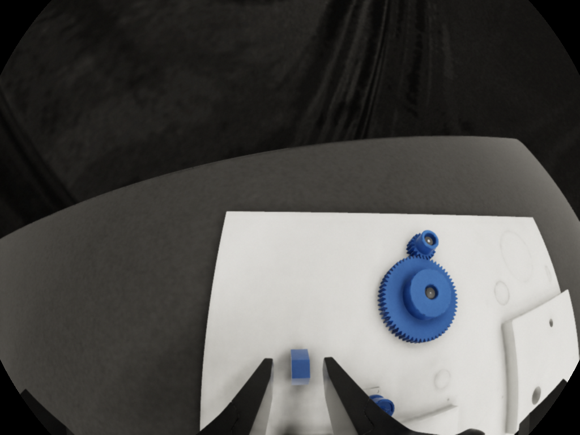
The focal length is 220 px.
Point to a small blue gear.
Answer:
[418,248]

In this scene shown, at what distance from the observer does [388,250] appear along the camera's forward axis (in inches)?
6.16

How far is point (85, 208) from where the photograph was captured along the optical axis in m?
0.191

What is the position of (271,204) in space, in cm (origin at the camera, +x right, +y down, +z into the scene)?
(-1.6, -1.1, 19.0)

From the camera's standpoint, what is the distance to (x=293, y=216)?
6.87 inches

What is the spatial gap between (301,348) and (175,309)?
9.2 cm

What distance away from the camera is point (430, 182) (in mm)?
207

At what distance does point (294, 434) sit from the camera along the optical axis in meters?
0.086

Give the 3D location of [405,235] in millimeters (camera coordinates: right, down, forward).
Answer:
(93, 15, 163)

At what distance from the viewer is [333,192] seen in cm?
19.7

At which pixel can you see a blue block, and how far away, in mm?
(299, 372), 90 mm

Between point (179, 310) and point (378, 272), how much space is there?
14.4 centimetres

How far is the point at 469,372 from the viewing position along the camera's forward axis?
0.311ft

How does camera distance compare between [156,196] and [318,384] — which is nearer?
[318,384]

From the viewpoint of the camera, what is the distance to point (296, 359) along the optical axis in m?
0.094

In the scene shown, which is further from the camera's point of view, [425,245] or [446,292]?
[425,245]

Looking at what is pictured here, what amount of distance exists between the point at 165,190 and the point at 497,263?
33.6 cm

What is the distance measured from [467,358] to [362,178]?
0.609 ft

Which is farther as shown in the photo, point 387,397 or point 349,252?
point 349,252

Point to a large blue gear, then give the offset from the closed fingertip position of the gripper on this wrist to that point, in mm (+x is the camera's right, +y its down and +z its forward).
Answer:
(402,316), offset (67, -11, 25)
